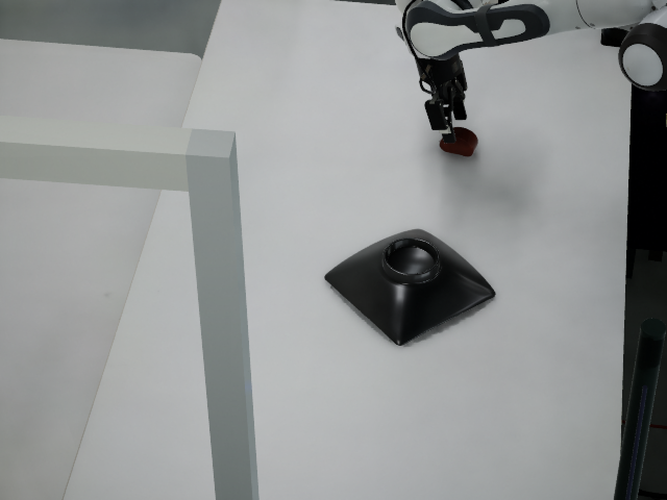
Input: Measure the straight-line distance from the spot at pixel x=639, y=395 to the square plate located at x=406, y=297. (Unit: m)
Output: About 0.97 metres.
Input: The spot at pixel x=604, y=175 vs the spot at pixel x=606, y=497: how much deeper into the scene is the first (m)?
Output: About 0.56 metres.
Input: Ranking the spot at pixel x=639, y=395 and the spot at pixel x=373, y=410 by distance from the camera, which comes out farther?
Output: The spot at pixel x=373, y=410.
